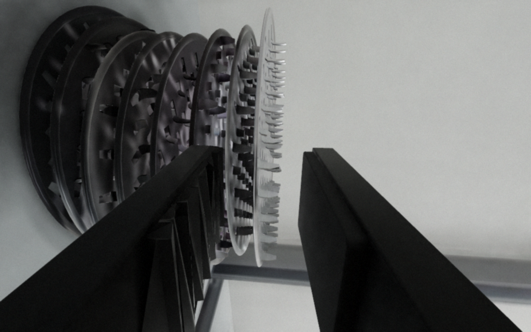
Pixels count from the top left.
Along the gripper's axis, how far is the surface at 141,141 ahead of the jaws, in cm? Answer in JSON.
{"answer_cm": 1.4}
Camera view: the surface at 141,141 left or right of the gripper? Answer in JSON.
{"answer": "left"}
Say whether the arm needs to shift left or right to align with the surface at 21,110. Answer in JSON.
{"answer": "left"}
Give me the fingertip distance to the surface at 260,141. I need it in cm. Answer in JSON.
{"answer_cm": 1.7}
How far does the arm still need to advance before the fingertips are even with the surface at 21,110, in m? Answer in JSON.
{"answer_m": 0.006}
